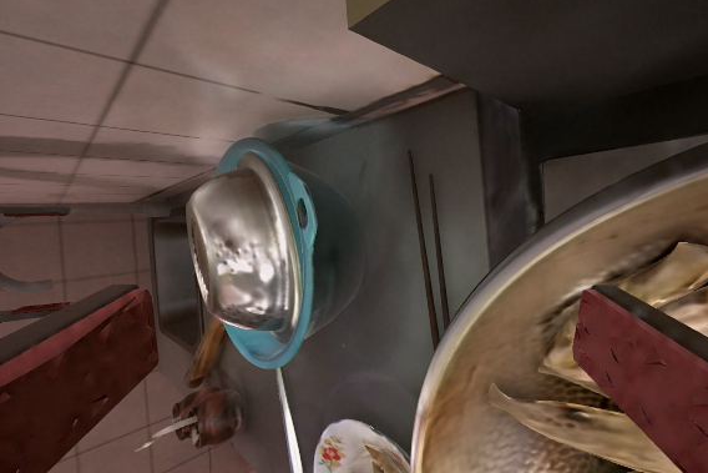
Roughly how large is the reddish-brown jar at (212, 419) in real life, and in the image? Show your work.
Physical size: about 9.9 cm
Opposite edges: (189, 432), (242, 405)
Size in pixels = sqrt((242 - 189)^2 + (432 - 405)^2) = 59 px
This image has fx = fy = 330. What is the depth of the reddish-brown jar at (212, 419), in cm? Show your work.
Depth = focal length * physical size / size in pixels = 330 * 9.9 / 59 = 55.4 cm
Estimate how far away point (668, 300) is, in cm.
14.9
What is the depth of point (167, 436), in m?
1.066
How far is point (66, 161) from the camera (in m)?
0.436
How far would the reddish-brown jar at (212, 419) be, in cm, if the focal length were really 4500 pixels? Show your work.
Depth = focal length * physical size / size in pixels = 4500 * 9.9 / 59 = 755.1 cm
